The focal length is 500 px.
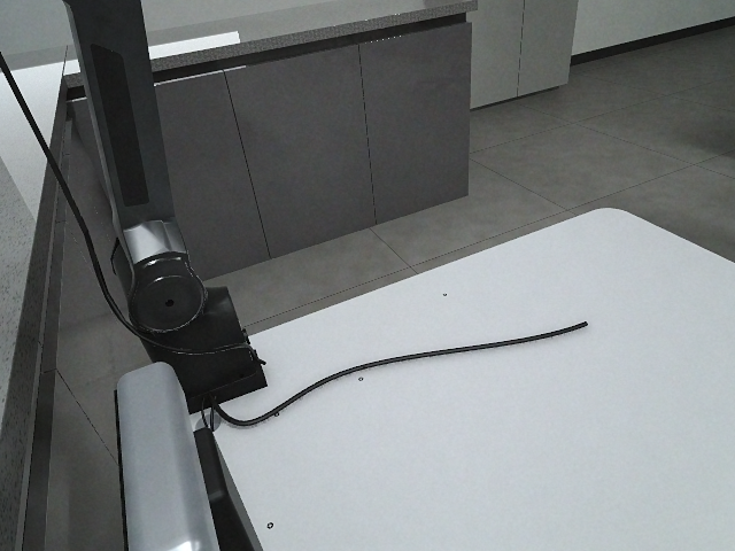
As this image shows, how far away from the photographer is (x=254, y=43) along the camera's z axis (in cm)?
165.9

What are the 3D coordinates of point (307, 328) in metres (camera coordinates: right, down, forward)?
(-0.072, 0.064, 0.596)

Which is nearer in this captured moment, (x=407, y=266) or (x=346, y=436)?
(x=346, y=436)

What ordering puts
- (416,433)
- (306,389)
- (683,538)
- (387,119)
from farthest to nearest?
(387,119)
(306,389)
(416,433)
(683,538)

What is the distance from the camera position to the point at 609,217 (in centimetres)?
73.6

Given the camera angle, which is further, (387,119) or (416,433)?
(387,119)

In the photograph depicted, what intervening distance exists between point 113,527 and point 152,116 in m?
0.515

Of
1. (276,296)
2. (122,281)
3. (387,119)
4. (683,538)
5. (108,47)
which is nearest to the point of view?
(108,47)

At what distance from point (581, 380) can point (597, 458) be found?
0.289ft

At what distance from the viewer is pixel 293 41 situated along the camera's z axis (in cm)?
171.1

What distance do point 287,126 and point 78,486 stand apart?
1.534 metres

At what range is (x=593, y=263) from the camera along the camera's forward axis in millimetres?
648

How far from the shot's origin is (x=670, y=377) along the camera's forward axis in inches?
19.15

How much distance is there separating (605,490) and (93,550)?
1.680 ft

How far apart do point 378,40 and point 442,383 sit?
5.484ft

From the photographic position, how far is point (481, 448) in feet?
1.451

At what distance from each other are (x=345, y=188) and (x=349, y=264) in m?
0.330

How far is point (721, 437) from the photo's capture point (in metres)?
0.428

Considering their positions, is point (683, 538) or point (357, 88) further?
point (357, 88)

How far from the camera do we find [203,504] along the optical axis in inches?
6.16

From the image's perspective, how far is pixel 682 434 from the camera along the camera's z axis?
0.434 metres

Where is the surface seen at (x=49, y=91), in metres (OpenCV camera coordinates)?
(-0.835, -0.485, 1.318)

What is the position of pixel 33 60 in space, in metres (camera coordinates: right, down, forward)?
(-1.164, -0.751, 1.750)
